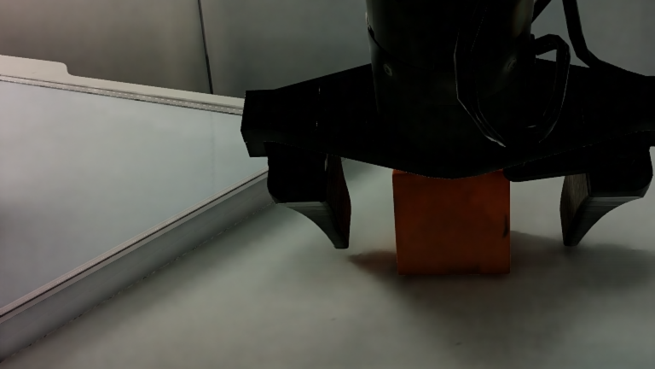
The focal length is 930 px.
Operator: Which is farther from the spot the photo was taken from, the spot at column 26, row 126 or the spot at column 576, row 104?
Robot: the spot at column 26, row 126
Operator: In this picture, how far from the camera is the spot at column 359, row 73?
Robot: about 38 centimeters
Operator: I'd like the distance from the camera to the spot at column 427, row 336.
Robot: about 37 centimeters
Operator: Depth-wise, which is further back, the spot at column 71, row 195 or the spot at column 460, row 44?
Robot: the spot at column 71, row 195
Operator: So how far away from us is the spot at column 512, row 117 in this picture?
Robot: about 34 centimeters
